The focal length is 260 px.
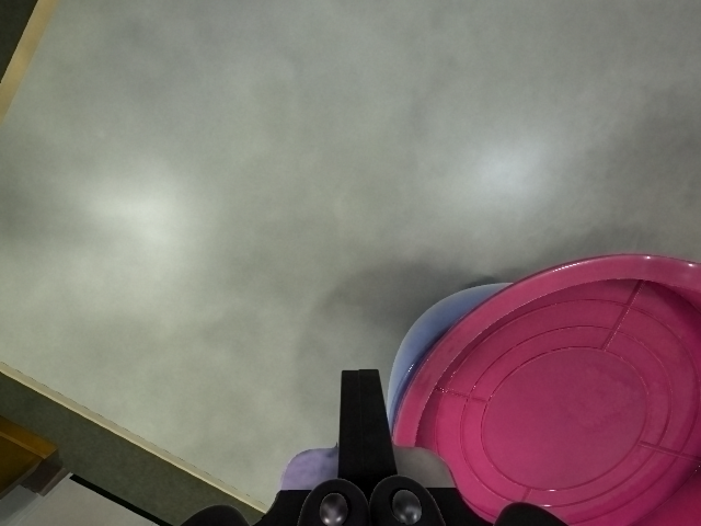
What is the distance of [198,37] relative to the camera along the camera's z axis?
162 mm

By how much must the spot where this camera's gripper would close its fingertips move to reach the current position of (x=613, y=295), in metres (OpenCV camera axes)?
(0.114, -0.031, 0.027)

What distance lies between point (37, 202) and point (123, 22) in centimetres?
13.0

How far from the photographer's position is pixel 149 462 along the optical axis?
1.107 metres

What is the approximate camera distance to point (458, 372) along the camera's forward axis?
0.406 feet

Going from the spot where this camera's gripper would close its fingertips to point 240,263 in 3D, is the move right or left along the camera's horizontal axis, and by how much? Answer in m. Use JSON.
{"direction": "left", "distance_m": 0.083}

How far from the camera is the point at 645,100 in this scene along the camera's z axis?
6.84 inches

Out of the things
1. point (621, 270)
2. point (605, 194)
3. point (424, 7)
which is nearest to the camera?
point (621, 270)

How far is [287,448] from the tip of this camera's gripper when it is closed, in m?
0.179

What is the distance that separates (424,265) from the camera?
0.192 metres

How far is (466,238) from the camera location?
0.189m

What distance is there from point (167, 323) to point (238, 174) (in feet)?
0.406

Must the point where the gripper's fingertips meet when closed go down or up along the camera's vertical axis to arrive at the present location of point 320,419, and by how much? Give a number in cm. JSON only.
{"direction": "down", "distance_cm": 8.2}

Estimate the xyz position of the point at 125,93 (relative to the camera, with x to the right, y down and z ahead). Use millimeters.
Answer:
(-144, -108, 167)

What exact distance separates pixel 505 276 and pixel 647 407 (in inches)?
3.73

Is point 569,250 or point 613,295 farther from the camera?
point 569,250

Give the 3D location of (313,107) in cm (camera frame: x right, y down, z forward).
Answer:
(-2.4, -10.1, 17.1)

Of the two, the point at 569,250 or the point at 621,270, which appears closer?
the point at 621,270

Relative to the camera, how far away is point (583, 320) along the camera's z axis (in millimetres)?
120

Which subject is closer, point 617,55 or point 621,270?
point 621,270

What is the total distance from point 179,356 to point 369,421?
0.196m

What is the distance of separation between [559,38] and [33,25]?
0.325 m

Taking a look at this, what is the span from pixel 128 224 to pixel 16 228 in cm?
7.7

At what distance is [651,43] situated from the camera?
0.167m

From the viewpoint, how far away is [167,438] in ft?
0.708

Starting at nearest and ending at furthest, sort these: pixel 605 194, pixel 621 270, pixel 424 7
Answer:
pixel 621 270
pixel 424 7
pixel 605 194

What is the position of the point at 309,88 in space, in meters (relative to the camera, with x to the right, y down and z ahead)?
(-0.026, -0.112, 0.169)
